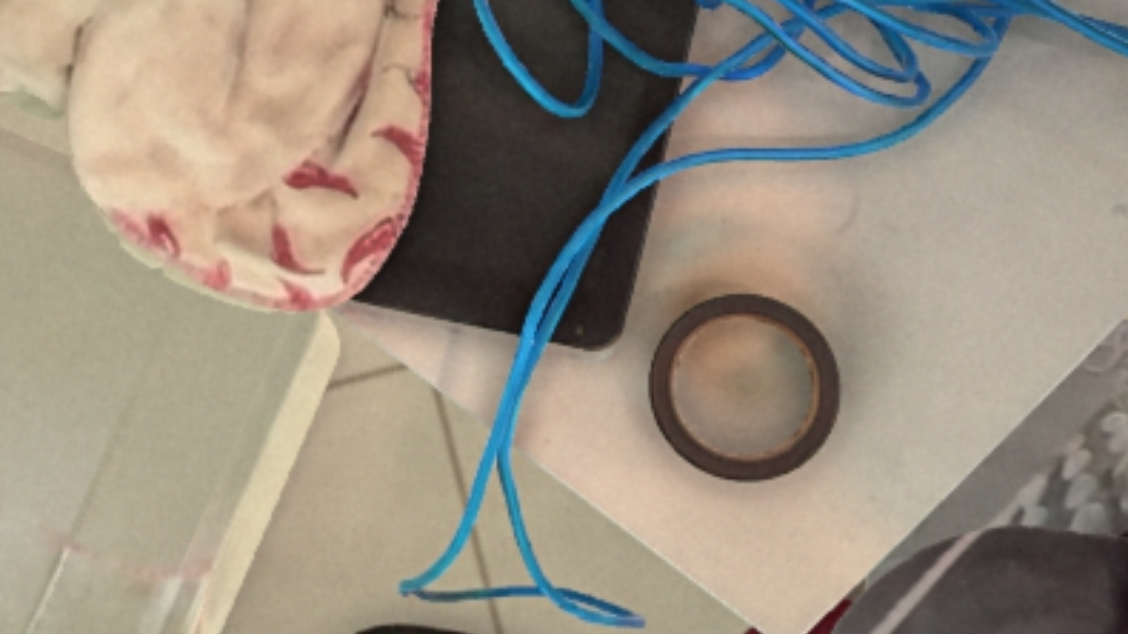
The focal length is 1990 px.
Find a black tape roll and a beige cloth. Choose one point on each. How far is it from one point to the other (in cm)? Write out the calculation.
Black tape roll: pixel (829, 401), depth ≈ 57.2 cm
Beige cloth: pixel (244, 4), depth ≈ 60.0 cm
Gap across the image ≈ 20.5 cm
Depth gap = 60.0 − 57.2 = 2.8 cm
Distance = √(gap across the image² + depth gap²) = √(20.5² + 2.8²) = 20.7 cm
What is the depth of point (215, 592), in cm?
127.7
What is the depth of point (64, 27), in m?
0.60
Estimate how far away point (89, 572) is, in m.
1.11
